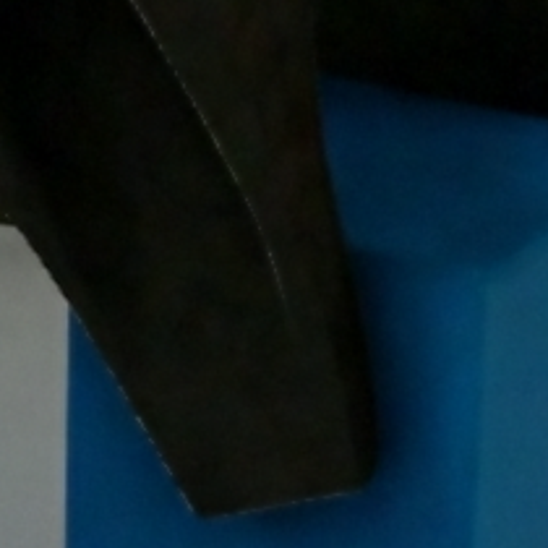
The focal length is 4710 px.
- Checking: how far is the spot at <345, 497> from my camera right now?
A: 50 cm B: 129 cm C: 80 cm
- A
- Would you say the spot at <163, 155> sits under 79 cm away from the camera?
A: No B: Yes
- B
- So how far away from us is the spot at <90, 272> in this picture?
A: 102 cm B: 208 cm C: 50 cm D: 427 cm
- C
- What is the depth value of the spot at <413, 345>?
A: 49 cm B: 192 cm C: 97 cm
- A
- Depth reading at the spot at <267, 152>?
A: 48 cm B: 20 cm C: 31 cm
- A
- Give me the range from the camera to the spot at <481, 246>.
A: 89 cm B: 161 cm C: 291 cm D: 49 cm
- D
